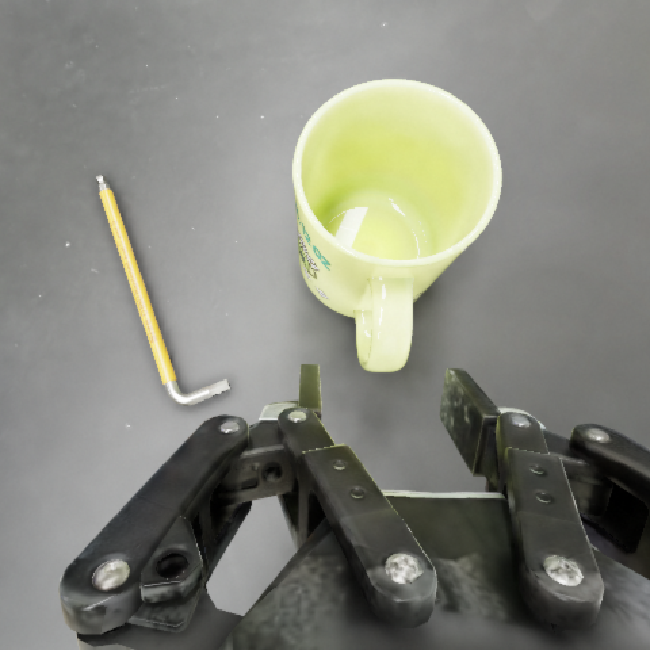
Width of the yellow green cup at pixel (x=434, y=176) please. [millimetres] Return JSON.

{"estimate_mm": 76}

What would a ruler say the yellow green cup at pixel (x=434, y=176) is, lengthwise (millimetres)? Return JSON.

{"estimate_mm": 116}

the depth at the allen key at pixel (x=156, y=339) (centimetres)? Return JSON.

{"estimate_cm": 25.2}

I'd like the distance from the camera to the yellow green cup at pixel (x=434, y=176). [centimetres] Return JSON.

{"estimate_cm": 23.1}

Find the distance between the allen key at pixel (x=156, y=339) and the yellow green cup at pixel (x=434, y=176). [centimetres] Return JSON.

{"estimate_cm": 17.9}

